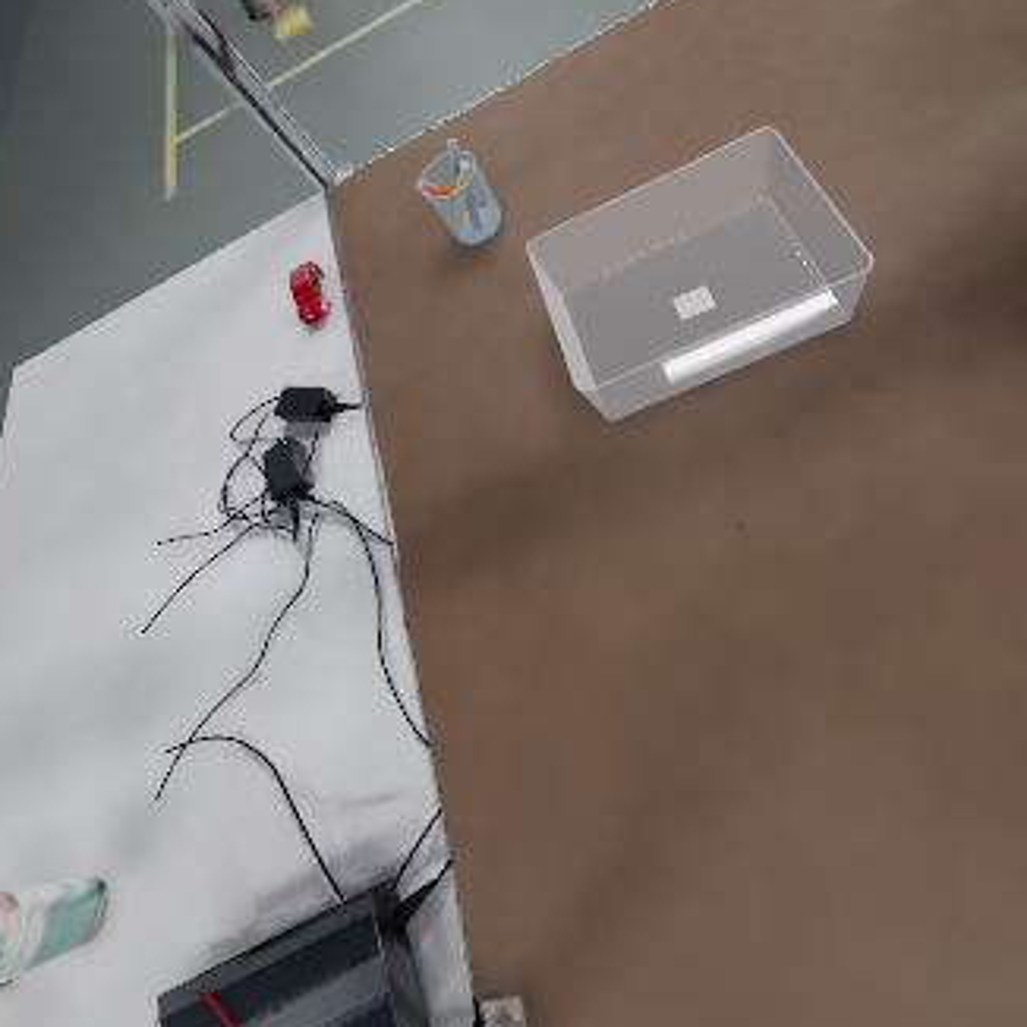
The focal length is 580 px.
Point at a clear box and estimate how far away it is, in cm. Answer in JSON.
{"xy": [625, 310], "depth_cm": 75.8}
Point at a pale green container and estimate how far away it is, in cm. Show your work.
Position in the image: (36, 930)
Edge pixels: (1, 891), (35, 966)
Span in the image = sqrt((35 - 1)**2 + (966 - 891)**2) = 82 px
Physical span ~ 8.2 cm
Distance from the camera = focal length * physical span / span in the image = 580 * 8.2 / 82 = 58.0 cm
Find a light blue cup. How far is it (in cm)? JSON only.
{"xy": [474, 196], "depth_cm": 83.0}
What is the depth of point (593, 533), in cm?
65.3
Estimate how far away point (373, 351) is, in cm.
87.4
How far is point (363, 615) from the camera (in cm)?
70.4
